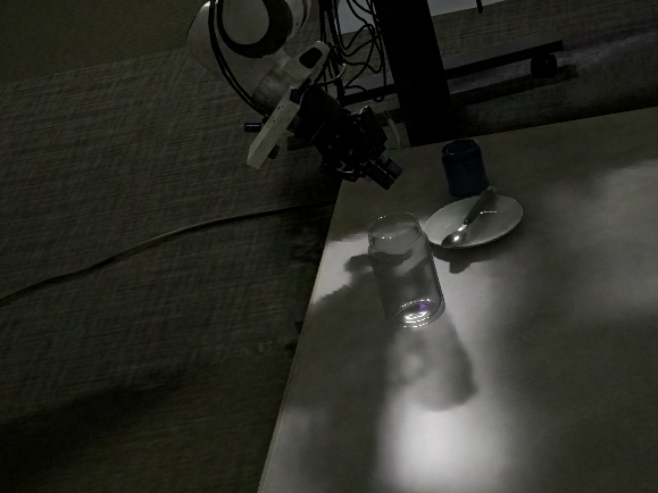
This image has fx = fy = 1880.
| depth at the spoon near 483,201 | 9 ft |
| depth of the clear jar near 405,244 | 8 ft |
| 3D dist the surface at 572,427 to the blue mug near 469,175 | 2 ft |
| lens-to-blue mug near 469,175 distance | 9 ft |
| depth reading for the surface at 518,292 | 8 ft |
